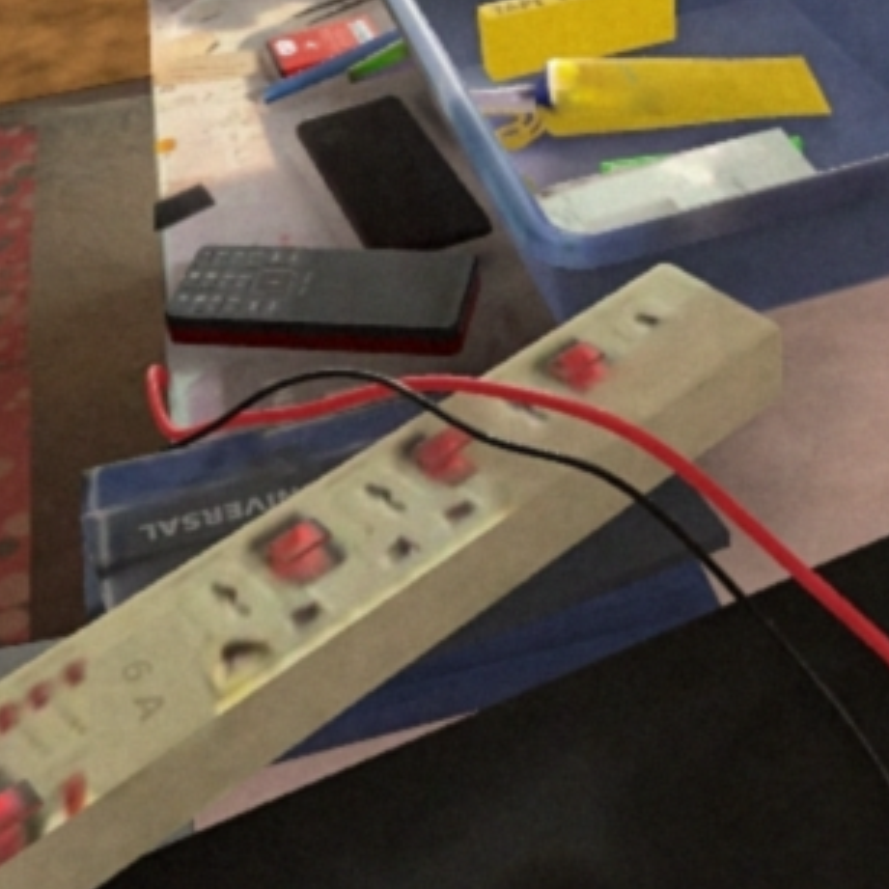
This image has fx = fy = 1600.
the keypad phone at pixel (x=363, y=282) range from camera (mm) = 596
the keypad phone at pixel (x=363, y=282) span (mm) = 114
direct distance the keypad phone at pixel (x=363, y=282)–the cream power strip at pixel (x=346, y=571) (mm) = 193
